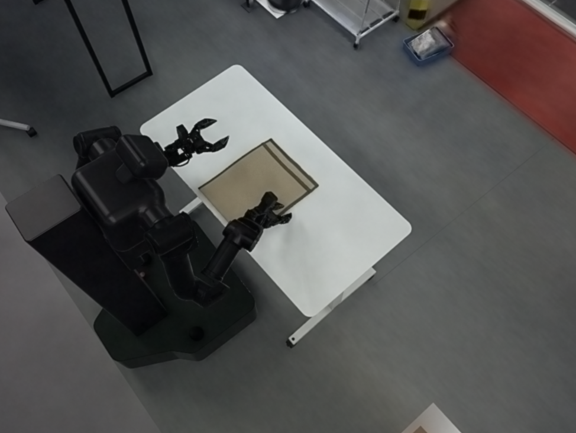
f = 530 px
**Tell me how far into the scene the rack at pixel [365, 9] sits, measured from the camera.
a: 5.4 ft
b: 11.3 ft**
b: 11.3 ft

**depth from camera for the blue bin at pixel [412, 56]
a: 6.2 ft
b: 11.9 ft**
b: 11.9 ft

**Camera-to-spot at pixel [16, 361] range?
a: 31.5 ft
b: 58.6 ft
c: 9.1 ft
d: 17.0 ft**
c: 9.1 ft

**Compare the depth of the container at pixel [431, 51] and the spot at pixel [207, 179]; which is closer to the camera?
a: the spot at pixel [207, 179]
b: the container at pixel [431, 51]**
a: the spot at pixel [207, 179]

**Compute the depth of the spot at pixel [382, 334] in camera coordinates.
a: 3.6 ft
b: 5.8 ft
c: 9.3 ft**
c: 9.3 ft

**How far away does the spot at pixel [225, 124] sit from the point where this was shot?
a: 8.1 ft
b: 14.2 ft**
a: 8.1 ft

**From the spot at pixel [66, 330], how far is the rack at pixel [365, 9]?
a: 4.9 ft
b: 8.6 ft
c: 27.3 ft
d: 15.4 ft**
b: 8.6 ft

